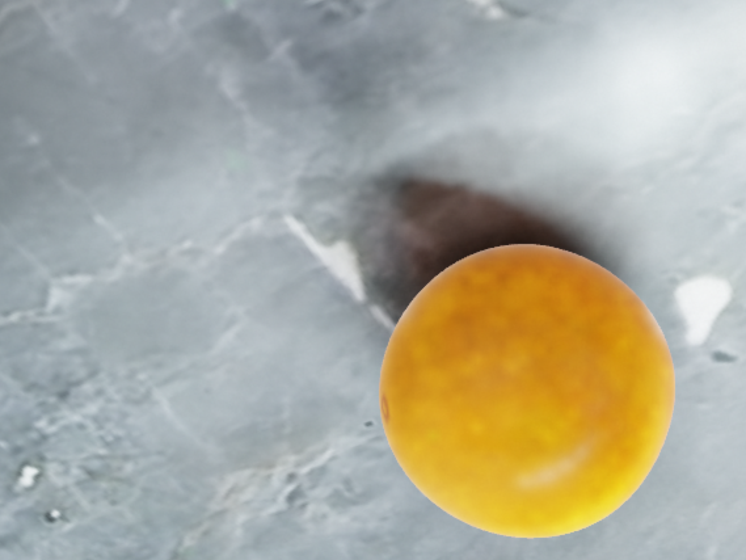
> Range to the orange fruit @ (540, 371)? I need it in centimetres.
Depth: 11.5 cm.
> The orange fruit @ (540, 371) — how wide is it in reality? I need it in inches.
My estimate is 1.2 in.
